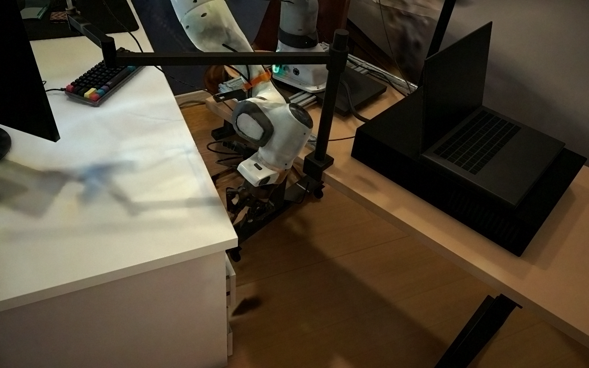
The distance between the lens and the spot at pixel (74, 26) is 92.4 cm.
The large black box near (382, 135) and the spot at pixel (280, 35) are 47.6 cm apart.
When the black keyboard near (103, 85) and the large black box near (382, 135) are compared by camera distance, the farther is the black keyboard.
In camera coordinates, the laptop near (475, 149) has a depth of 110.0 cm.
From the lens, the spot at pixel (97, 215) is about 100.3 cm away.
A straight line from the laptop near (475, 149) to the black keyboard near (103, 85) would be 105.7 cm long.
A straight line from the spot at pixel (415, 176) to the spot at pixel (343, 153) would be 22.1 cm long.
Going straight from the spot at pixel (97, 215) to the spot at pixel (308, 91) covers 70.4 cm.
